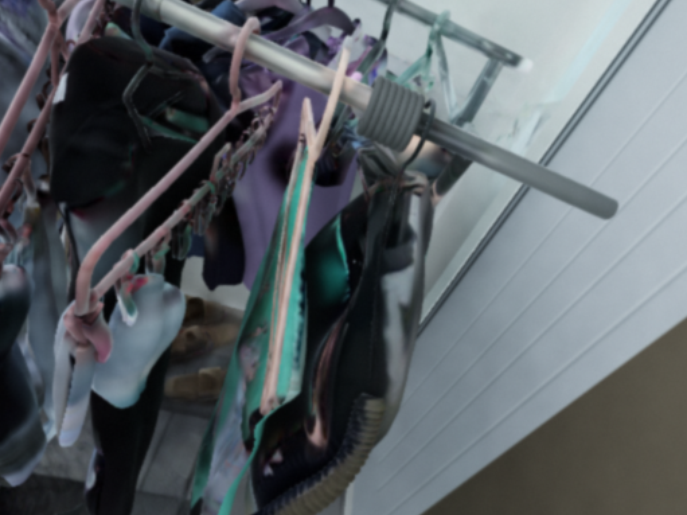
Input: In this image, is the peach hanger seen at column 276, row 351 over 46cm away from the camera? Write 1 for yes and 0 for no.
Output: 0
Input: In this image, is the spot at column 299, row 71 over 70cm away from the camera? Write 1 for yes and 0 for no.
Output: 0
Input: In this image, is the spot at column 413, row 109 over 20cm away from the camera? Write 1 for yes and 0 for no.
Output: 1
